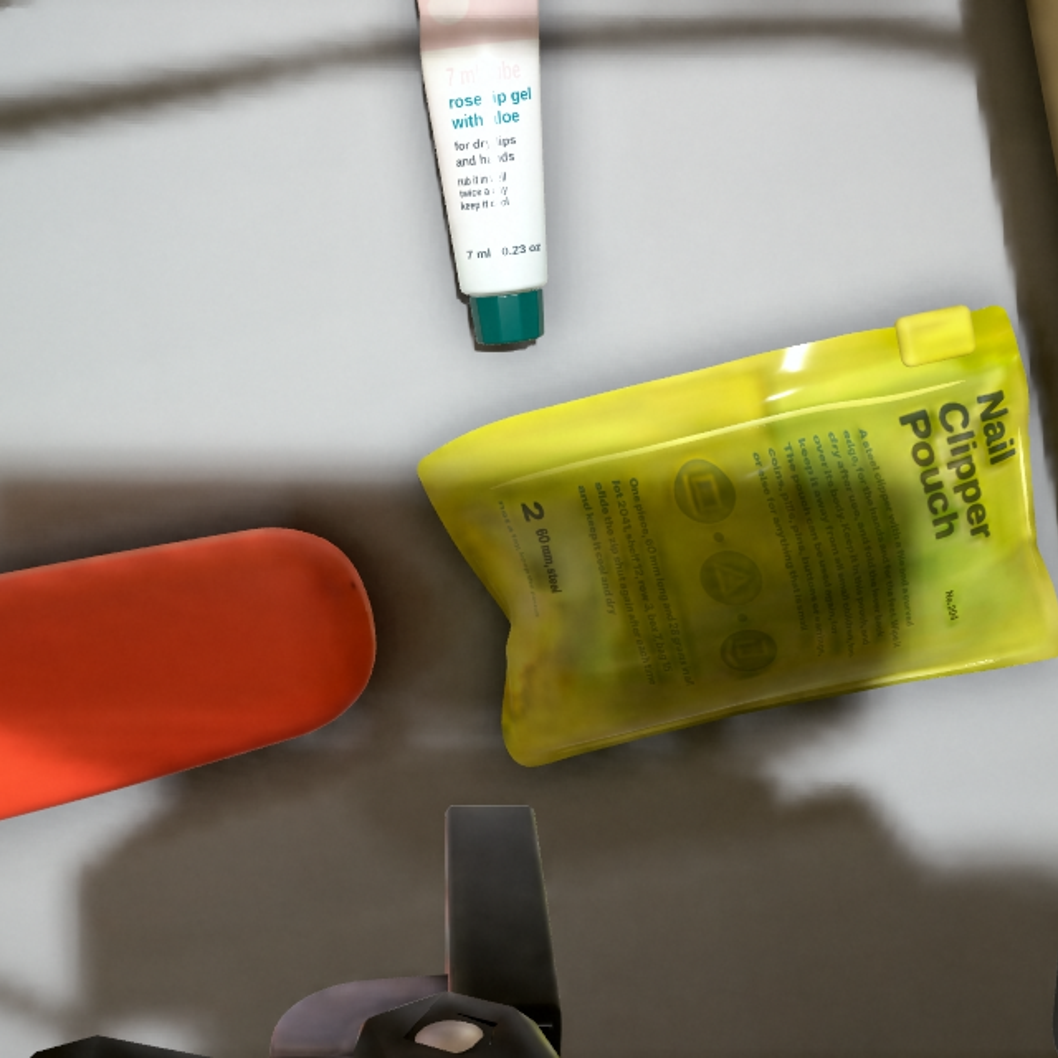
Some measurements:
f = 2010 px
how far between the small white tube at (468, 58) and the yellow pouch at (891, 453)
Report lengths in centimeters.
approximately 9.3 centimeters

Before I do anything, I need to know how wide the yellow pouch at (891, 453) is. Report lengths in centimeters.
approximately 5.9 centimeters

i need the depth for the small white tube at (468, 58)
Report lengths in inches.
approximately 12.5 inches

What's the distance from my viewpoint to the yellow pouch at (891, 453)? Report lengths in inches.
approximately 12.8 inches

